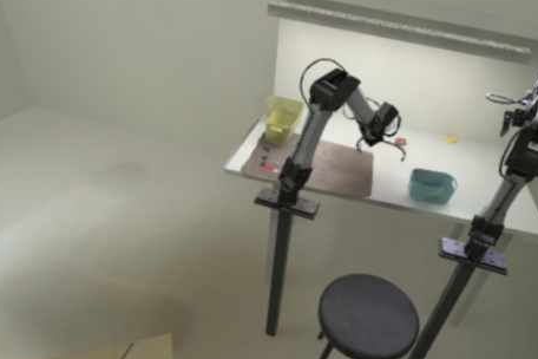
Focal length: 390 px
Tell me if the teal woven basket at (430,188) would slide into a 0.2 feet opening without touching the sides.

no

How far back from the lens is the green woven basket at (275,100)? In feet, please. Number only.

6.0

